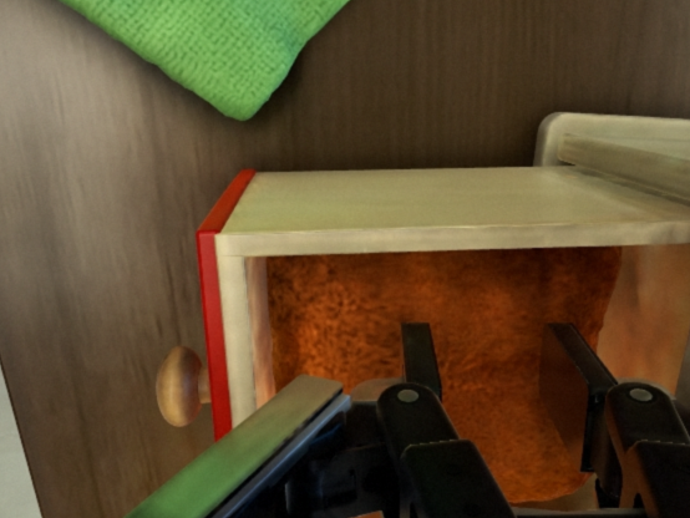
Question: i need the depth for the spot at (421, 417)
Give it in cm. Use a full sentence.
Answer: The spot at (421, 417) sits 11.4 centimeters from the camera.

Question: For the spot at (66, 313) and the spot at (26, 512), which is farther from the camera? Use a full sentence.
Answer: Depth comparison of the spot at (66, 313) and the spot at (26, 512): the farther is the spot at (26, 512).

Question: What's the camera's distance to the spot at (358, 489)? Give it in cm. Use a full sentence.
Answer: Seen from the camera, the spot at (358, 489) lies at a depth of 11.7 centimeters.

